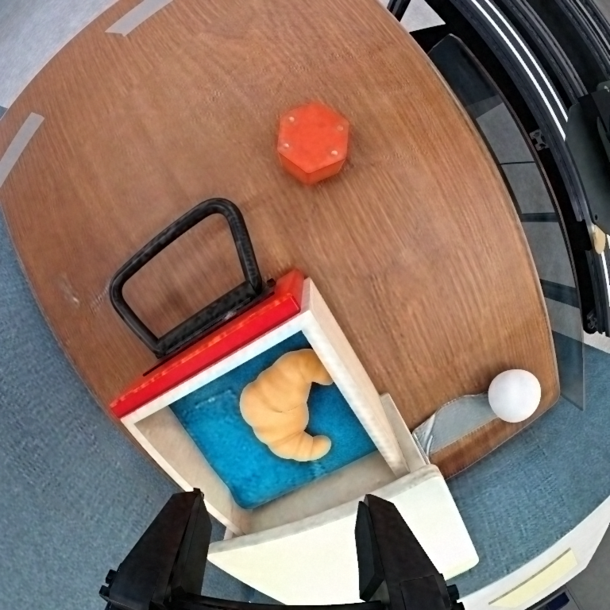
Sideways distance, fingertips to the orange toy croissant?
Answer:
Roughly 1.0 cm left for the orange toy croissant.
The gripper should point straight at the drawer at (243, 338). How far must it move in each in-plane direction?
Answer:
Translate 1.7 cm left and 5.0 cm up.
Would a move to the left bring the gripper in line with the white egg? Write 1 for yes and 0 for no.
Answer:
0
